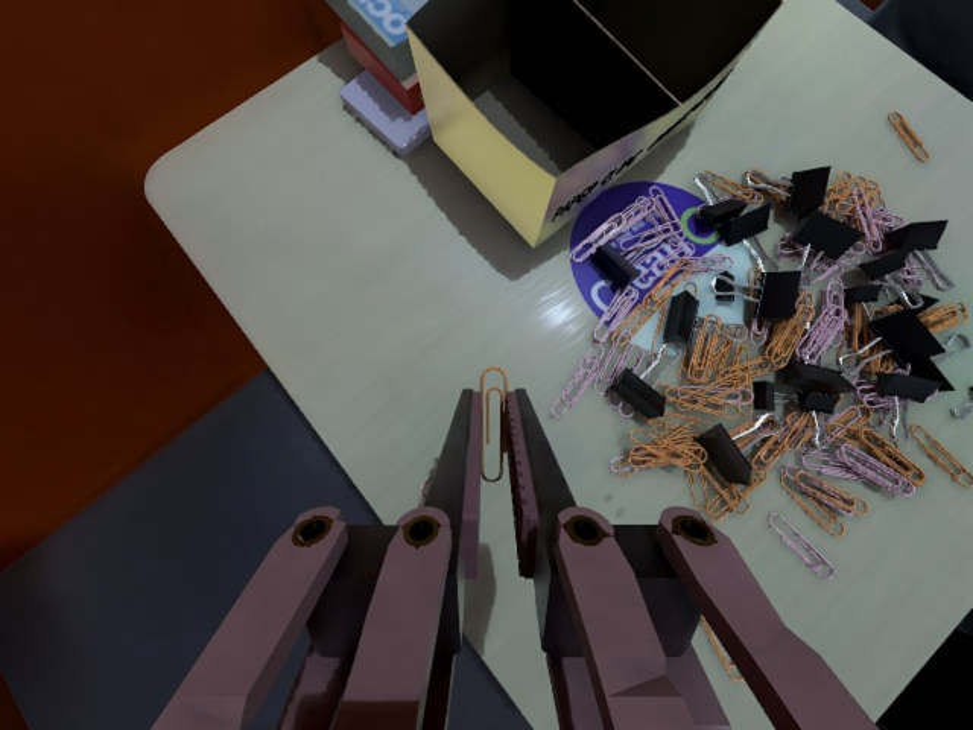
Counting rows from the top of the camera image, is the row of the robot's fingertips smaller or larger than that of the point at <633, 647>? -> smaller
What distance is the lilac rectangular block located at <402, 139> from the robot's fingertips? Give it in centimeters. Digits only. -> 23.2
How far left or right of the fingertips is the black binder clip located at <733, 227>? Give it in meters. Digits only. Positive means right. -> +0.171
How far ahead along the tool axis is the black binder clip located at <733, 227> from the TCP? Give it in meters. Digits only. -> 0.133
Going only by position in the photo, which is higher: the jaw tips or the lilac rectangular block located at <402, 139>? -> the lilac rectangular block located at <402, 139>
